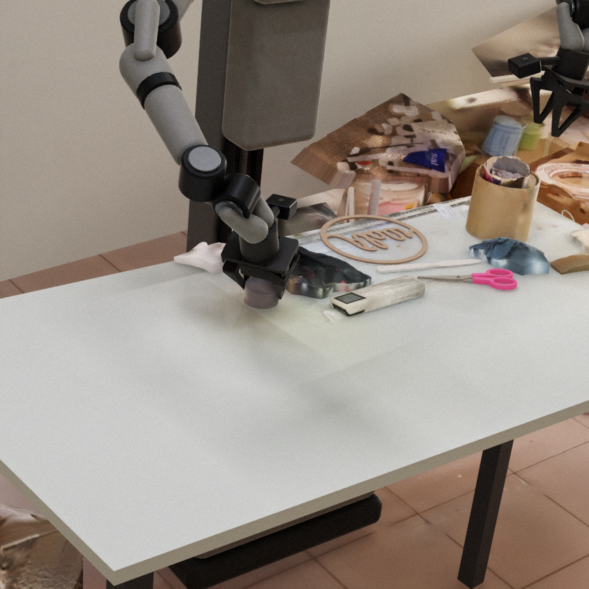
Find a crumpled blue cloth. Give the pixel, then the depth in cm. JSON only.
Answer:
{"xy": [522, 253], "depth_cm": 219.8}

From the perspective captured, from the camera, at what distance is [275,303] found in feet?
6.572

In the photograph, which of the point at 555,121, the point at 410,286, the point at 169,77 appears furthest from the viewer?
the point at 555,121

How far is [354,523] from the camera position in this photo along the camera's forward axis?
2781mm

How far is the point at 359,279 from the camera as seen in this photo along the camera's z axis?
2086mm

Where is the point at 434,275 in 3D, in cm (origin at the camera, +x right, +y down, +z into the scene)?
(22.8, -3.1, 214.8)

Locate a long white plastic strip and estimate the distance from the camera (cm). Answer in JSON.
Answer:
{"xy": [429, 265], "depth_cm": 217.9}

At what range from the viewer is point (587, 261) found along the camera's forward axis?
2.233 m

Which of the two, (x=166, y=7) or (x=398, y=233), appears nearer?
(x=166, y=7)

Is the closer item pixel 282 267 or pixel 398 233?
pixel 282 267

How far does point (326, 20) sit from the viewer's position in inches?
92.74

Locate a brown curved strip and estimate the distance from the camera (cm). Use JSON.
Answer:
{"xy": [571, 262], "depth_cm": 222.5}

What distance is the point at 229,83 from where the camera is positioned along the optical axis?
7.780 feet

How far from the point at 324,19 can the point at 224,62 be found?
0.212 meters

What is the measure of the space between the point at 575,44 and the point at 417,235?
415 mm

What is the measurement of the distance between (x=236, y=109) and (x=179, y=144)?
0.535 metres

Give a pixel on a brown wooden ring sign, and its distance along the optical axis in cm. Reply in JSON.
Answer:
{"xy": [380, 244], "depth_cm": 223.5}

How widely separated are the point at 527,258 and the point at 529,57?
33.2 cm

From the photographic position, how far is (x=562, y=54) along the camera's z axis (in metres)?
2.184

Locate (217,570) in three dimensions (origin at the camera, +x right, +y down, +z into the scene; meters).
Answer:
(-0.152, 0.542, 2.586)

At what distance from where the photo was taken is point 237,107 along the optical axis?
2368 millimetres
